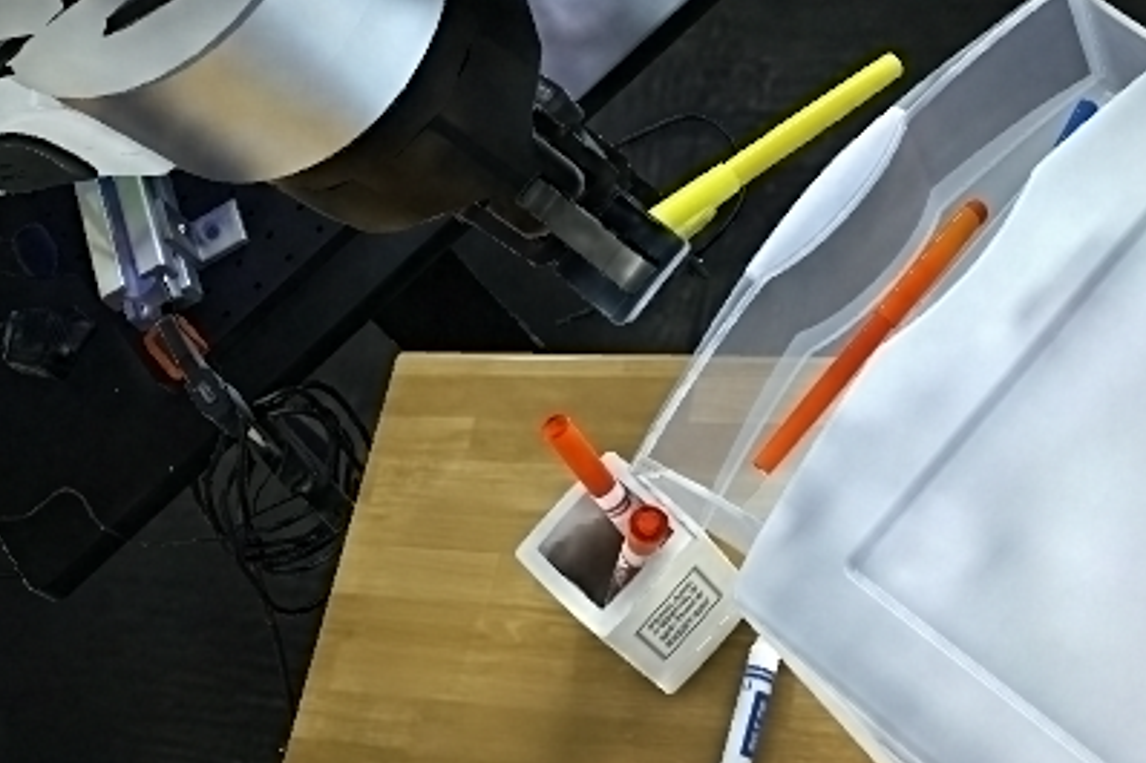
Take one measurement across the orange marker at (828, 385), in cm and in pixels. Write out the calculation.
Real size ≈ 7.4 cm
Opposite edges: (760, 469), (884, 319)
Apparent size = √((884 - 760)² + (469 - 319)²) = 195 px
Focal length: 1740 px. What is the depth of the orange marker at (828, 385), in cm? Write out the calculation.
Distance = focal length × real size / apparent size = 1740 × 7.4 / 195 = 66.0 cm
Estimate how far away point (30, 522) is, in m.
1.046
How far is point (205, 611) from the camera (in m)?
1.925
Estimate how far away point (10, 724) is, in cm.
194.2
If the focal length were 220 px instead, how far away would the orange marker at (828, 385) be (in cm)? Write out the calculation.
Distance = focal length × real size / apparent size = 220 × 7.4 / 195 = 8.3 cm
